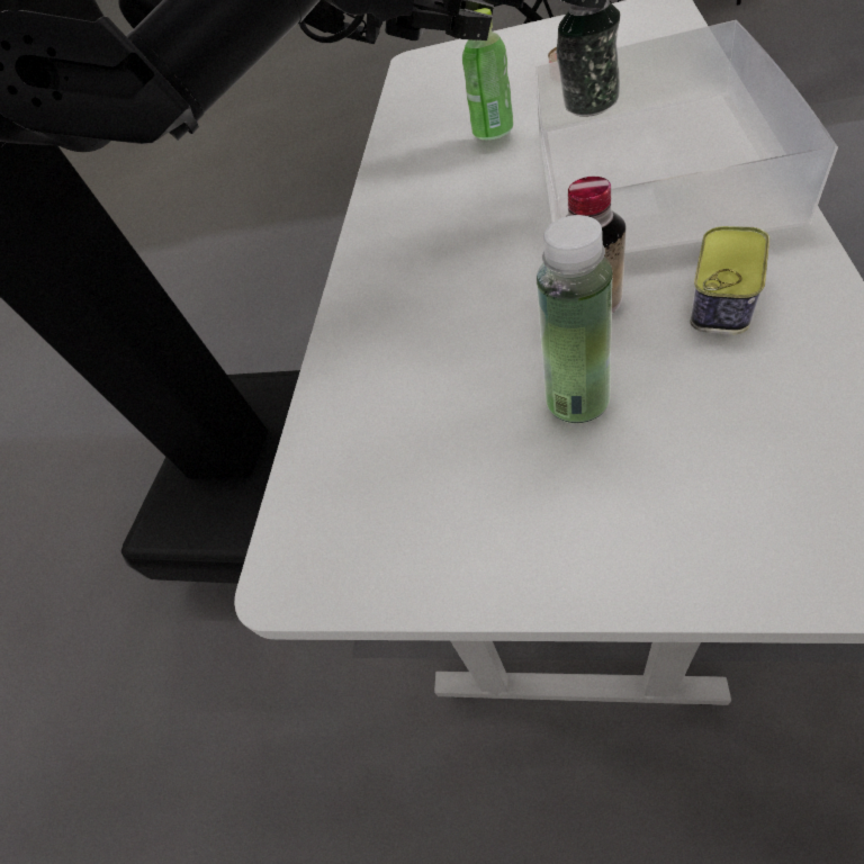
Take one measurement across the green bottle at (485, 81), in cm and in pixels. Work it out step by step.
Physical span ≈ 5.9 cm
Opposite edges: (465, 83), (508, 79)
Apparent span = √((508 − 465)² + (83 − 79)²) = 43 px
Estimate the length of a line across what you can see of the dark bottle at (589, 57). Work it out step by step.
Physical span ≈ 6.8 cm
Opposite edges: (557, 57), (618, 58)
Apparent span = √((618 − 557)² + (58 − 57)²) = 61 px
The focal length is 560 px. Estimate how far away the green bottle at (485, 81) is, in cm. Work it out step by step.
Distance from the camera = focal length × physical span ÷ apparent span = 560 × 5.9 ÷ 43 = 76.8 cm
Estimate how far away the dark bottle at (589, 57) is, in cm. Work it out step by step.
Distance from the camera = focal length × physical span ÷ apparent span = 560 × 6.8 ÷ 61 = 62.4 cm
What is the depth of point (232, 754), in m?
1.162
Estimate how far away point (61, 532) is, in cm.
165.1
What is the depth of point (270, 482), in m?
0.544
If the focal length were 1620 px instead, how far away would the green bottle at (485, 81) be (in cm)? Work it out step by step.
Distance from the camera = focal length × physical span ÷ apparent span = 1620 × 5.9 ÷ 43 = 222.3 cm
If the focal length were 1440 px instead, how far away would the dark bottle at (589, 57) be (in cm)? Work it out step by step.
Distance from the camera = focal length × physical span ÷ apparent span = 1440 × 6.8 ÷ 61 = 160.5 cm
